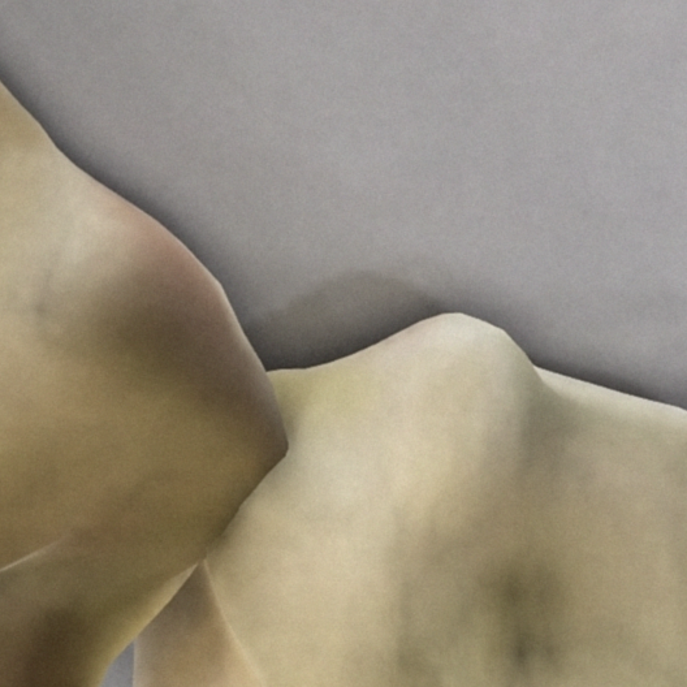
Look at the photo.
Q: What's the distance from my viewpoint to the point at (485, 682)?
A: 9 cm.
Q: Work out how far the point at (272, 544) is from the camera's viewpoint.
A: 8 cm.
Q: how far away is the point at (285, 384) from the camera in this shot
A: 10 cm.
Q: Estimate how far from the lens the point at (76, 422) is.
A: 8 cm.
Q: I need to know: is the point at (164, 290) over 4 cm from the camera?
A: Yes.
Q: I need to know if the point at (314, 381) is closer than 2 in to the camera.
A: No.
